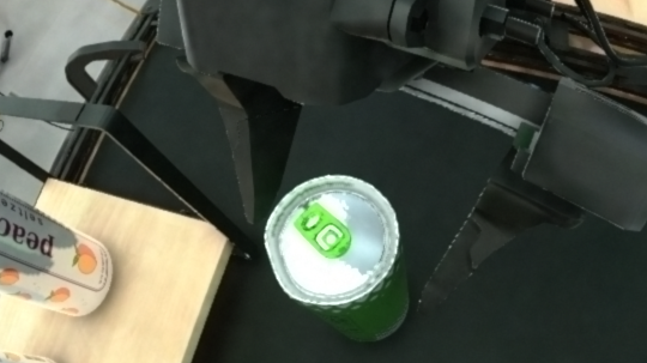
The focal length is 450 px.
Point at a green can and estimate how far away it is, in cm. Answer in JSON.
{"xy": [339, 225], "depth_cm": 17.0}
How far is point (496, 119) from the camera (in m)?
0.127
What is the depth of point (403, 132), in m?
0.327
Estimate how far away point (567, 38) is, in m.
0.312
